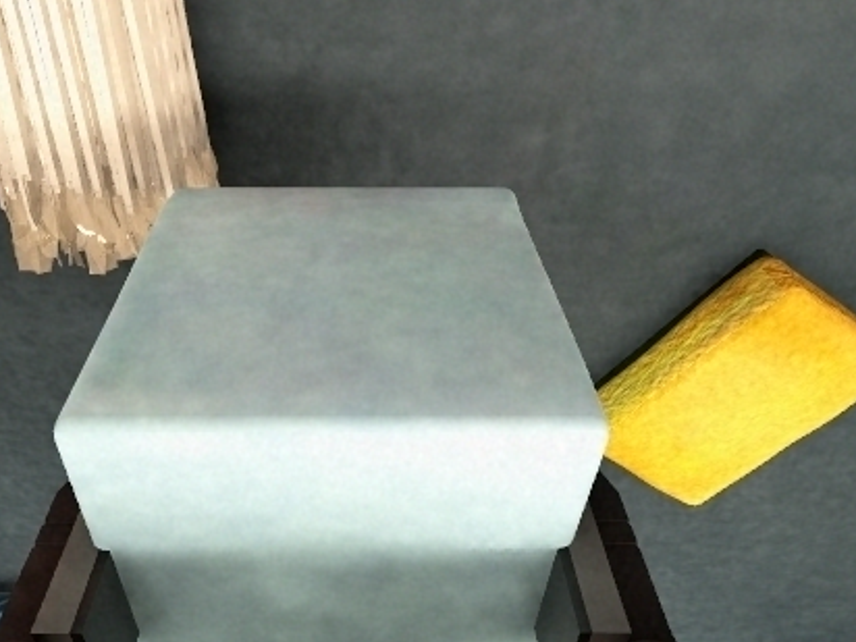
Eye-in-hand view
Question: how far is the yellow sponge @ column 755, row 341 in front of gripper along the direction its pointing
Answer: 0.112 m.

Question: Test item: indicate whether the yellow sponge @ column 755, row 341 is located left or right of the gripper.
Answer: Right.

